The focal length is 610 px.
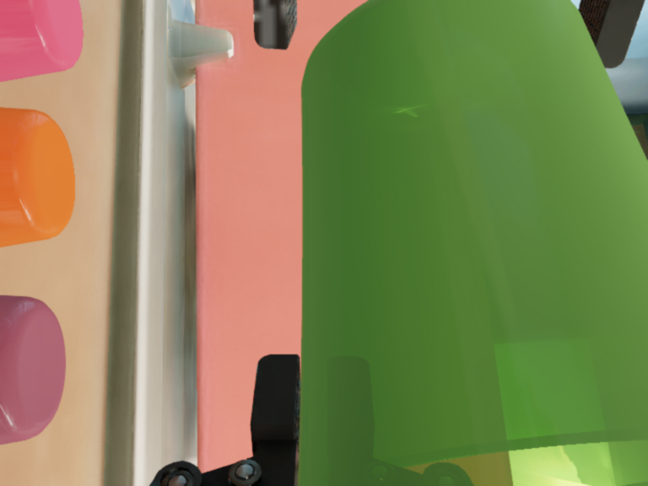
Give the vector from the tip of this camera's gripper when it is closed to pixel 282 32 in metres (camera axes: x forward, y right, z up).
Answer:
(0.020, -0.008, 0.078)

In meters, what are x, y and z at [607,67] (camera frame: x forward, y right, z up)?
(0.141, 0.065, 0.040)

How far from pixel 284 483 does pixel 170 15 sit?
2.349 ft

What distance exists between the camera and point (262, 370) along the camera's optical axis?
0.374 feet

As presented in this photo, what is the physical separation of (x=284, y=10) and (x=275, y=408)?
0.09 metres

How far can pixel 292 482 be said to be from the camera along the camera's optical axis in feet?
0.32

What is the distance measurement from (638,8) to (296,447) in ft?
0.38

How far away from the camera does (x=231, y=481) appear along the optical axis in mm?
94

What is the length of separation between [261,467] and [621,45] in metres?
0.12

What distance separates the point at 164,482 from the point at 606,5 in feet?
0.42

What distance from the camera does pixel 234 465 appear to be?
0.10 m

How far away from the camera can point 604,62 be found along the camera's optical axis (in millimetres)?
140

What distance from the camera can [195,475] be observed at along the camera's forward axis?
0.310 ft

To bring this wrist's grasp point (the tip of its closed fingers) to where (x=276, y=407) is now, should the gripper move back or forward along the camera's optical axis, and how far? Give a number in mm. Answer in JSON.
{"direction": "back", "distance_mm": 17}

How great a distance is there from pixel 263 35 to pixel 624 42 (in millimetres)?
82

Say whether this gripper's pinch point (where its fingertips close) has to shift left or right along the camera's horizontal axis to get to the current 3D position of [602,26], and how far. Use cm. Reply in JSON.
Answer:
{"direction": "right", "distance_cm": 6.4}

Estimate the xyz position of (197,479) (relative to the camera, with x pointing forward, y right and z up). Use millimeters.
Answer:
(94, -19, -36)

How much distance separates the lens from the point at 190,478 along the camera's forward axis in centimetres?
9.5

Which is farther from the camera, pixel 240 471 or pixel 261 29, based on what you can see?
pixel 261 29

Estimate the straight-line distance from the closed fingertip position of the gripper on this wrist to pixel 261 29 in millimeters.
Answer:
83

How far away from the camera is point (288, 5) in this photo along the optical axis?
0.465ft

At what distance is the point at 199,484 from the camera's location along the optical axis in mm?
93

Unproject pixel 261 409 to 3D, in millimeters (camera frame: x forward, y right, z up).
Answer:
(106, -11, -29)

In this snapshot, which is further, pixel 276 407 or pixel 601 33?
pixel 601 33

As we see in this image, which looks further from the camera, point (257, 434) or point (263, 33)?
point (263, 33)
